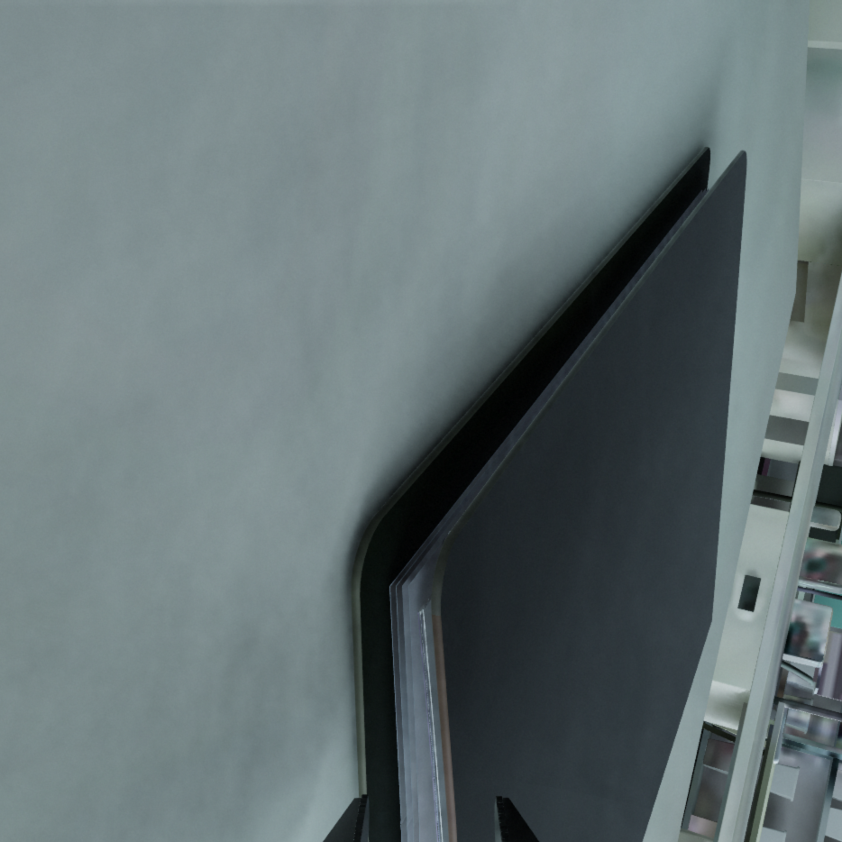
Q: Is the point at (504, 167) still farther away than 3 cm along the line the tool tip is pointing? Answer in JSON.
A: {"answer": true}
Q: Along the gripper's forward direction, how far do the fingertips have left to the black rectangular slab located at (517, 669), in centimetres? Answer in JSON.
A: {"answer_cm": 4}
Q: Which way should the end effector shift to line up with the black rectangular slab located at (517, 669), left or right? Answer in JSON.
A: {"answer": "right"}
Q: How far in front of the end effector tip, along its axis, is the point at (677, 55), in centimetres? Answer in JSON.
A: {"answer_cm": 22}
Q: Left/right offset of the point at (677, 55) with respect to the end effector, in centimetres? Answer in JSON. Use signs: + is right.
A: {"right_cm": 8}
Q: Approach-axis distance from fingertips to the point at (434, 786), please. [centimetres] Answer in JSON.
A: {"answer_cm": 2}
